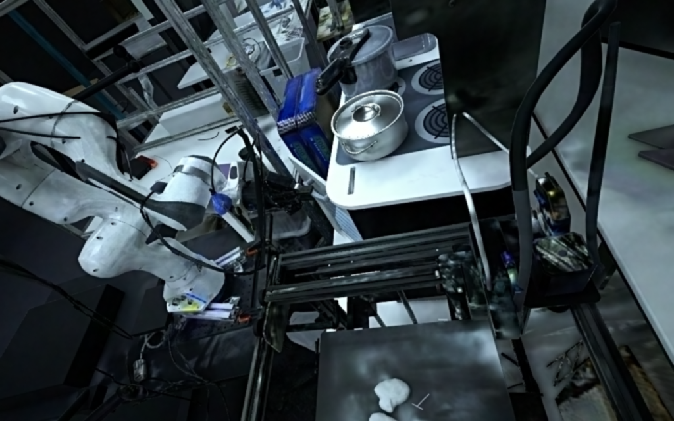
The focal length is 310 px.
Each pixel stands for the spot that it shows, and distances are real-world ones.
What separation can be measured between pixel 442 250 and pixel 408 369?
0.157 m

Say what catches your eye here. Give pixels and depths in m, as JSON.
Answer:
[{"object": "silver cookware", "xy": [378, 117], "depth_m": 0.482}, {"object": "grey cookware", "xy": [380, 40], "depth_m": 0.559}]

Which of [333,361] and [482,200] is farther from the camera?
[482,200]

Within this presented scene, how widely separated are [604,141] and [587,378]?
0.668 m

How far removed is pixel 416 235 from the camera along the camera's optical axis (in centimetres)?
44.6

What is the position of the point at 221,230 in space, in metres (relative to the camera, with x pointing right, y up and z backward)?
(-0.488, -0.085, -1.326)

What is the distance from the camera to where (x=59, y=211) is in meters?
0.710

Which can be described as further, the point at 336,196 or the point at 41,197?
the point at 41,197

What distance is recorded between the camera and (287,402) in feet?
5.522

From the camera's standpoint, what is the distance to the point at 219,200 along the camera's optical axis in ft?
2.184

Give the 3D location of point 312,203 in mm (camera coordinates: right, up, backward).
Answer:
(-154, 44, -2015)

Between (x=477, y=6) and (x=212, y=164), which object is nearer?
(x=477, y=6)

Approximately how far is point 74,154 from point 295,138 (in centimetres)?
94.7

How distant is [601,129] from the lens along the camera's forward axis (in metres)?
0.220

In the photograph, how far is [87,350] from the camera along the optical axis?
3.594ft

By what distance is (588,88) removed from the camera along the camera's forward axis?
0.822ft

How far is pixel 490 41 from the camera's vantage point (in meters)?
0.323

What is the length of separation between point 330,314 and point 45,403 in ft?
3.895
